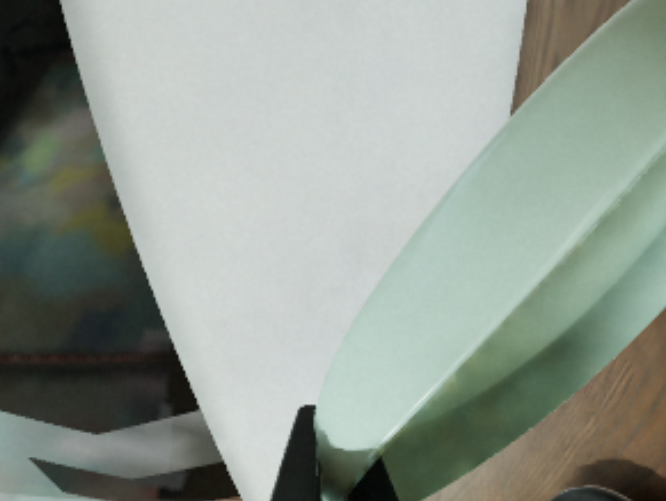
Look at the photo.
Which one is deeper in the image, the spot at column 287, row 271 or the spot at column 449, row 69? Answer: the spot at column 287, row 271
Which of the two, the spot at column 465, row 486 or the spot at column 445, row 355, is further from the camera? Answer: the spot at column 465, row 486
Under 0.1 metres from the camera, the spot at column 452, row 298? Answer: yes
In three-dimensional space, how far apart are the spot at column 449, row 69 and the spot at column 230, row 234? Answer: roughly 0.270 metres
Which is more close to camera, the spot at column 300, row 481 or the spot at column 230, row 234? Answer: the spot at column 300, row 481
If I drew a straight line from the spot at column 465, row 486 to the spot at column 300, row 481, how long would it be? Answer: roughly 0.780 metres
The spot at column 452, row 298 and the spot at column 445, row 355: distance? Answer: roughly 0.007 metres
